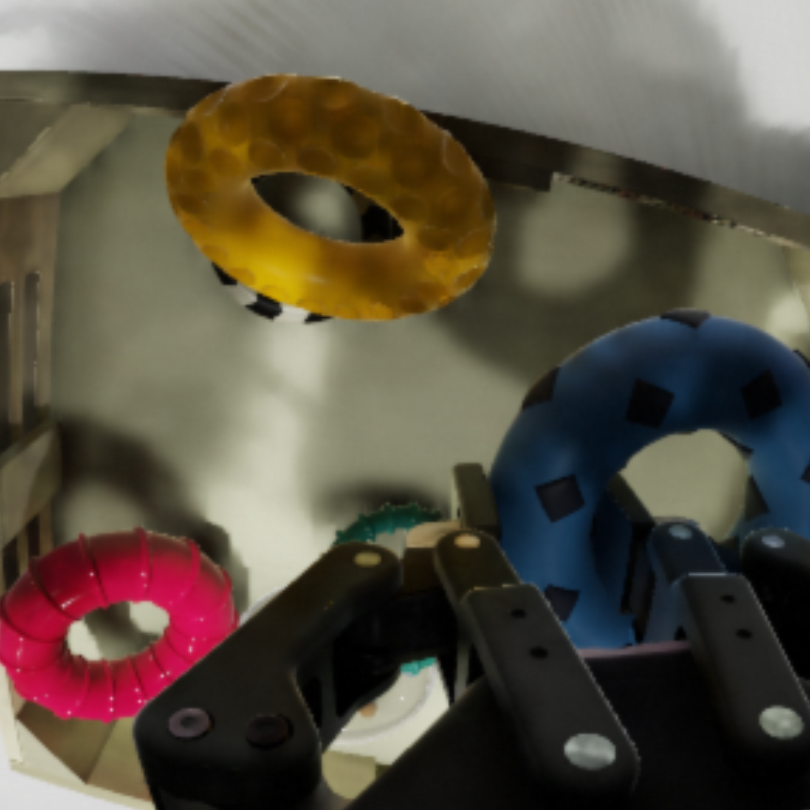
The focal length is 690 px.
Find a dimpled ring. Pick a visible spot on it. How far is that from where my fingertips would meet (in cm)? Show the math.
Where the fingertips would meet: at (531, 495), depth ≈ 16.8 cm
Dimpled ring: at (227, 213), depth ≈ 17.4 cm
Ahead = object depth - fingertip depth = 17.4 - 16.8 = 0.6 cm
Right of the fingertips ≈ -7.7 cm
Down from the fingertips ≈ -7.3 cm
Straight-line distance = √(ahead² + right² + down²) = √(0.6² + (-7.7)² + (-7.3)²) = 10.6 cm
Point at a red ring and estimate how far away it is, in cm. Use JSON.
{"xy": [43, 605], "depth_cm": 20.5}
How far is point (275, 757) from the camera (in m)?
0.073
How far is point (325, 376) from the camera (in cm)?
23.6
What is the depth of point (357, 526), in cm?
23.6
